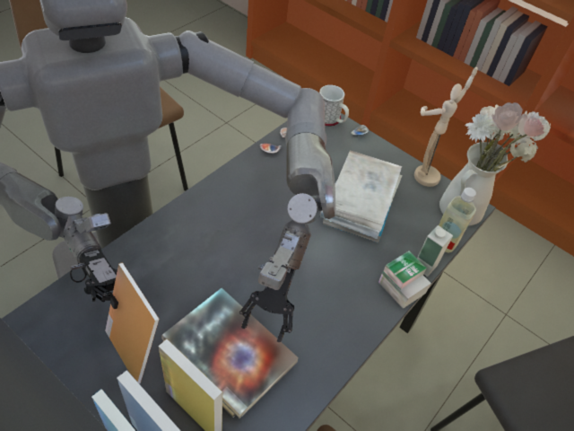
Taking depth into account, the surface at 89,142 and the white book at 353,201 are 0.67m apart.
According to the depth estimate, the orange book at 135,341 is 1.10m from the camera.
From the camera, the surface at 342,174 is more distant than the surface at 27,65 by 0.40m.
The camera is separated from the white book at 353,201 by 1.47m.
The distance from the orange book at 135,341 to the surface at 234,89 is 0.60m.
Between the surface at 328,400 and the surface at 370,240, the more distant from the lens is the surface at 370,240.
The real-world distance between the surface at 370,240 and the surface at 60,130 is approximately 0.81m.
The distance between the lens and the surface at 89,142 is 1.24m.
